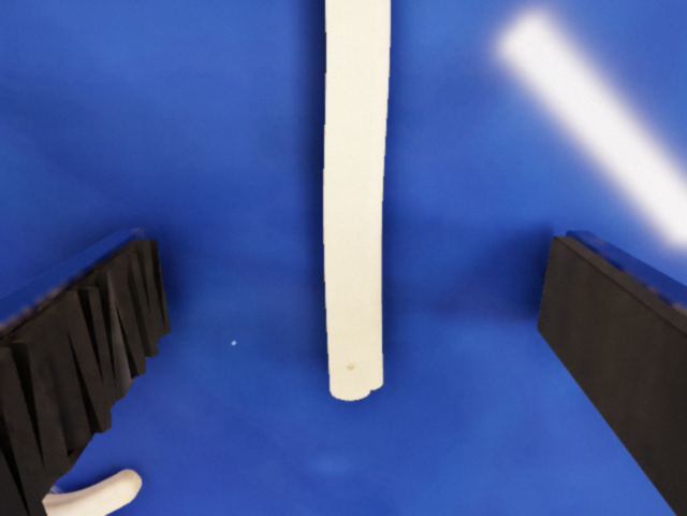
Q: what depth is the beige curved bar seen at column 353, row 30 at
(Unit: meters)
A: 0.071 meters.
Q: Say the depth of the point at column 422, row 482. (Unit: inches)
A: 4.1 inches.
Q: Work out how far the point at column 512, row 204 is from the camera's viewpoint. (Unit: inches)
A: 3.5 inches.
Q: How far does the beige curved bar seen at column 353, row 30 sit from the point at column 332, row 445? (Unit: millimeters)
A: 82 millimeters.
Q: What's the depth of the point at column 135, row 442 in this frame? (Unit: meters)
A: 0.102 meters.
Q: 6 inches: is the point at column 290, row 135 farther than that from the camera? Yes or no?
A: No.
